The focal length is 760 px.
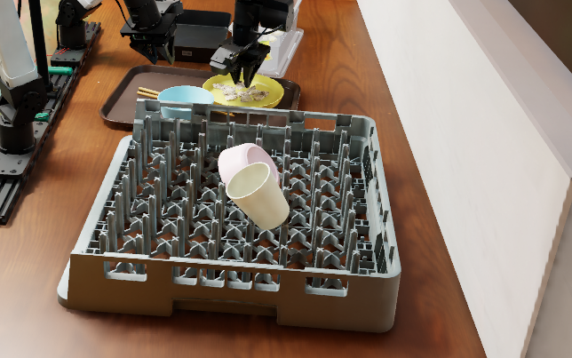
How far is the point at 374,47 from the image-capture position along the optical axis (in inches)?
80.53

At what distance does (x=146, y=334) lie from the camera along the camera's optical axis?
1.08 metres

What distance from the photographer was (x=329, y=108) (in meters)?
1.72

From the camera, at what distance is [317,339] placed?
1.09m

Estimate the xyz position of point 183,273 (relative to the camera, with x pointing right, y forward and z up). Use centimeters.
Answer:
(-16.0, 119.4, -14.7)

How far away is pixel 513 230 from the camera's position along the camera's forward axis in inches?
39.33

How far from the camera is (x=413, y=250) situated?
50.77 inches

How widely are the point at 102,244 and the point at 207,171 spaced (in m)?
0.36

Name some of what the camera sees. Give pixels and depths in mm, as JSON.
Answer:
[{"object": "grey dishwasher rack", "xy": [309, 147], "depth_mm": 1515}]

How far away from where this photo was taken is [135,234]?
1.27 metres

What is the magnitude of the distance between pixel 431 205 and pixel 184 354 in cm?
57.5

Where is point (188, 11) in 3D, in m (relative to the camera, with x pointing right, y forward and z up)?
(-0.269, 2.074, 0.461)

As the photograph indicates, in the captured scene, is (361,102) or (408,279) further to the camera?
(361,102)

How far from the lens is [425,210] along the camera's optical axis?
1.39 m

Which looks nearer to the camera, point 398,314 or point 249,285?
point 249,285

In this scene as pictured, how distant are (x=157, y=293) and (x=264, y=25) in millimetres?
737

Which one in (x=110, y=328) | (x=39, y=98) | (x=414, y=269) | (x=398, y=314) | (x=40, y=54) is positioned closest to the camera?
(x=110, y=328)

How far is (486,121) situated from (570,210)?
11.73 inches
